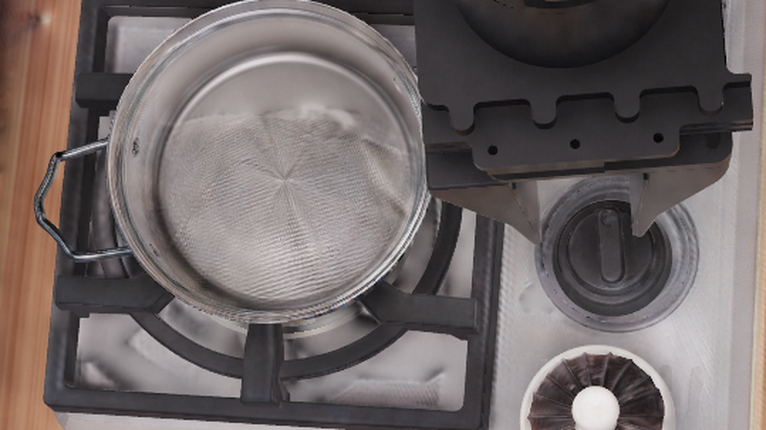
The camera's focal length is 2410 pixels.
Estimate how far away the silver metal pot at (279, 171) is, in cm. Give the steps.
Physical size ≈ 9.8 cm
Edge pixels: (190, 306), (310, 0)
Apparent size = √((310 − 190)² + (306 − 0)²) = 329 px
Depth = focal length × physical size ÷ apparent size = 2410 × 9.8 ÷ 329 = 71.8 cm
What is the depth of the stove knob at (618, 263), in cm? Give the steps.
Physical size ≈ 3.6 cm
Edge pixels: (561, 227), (662, 290)
Apparent size = √((662 − 561)² + (290 − 227)²) = 119 px
Depth = focal length × physical size ÷ apparent size = 2410 × 3.6 ÷ 119 = 72.9 cm
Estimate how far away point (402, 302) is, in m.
0.723
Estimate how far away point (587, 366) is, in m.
0.706
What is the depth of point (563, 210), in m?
0.738
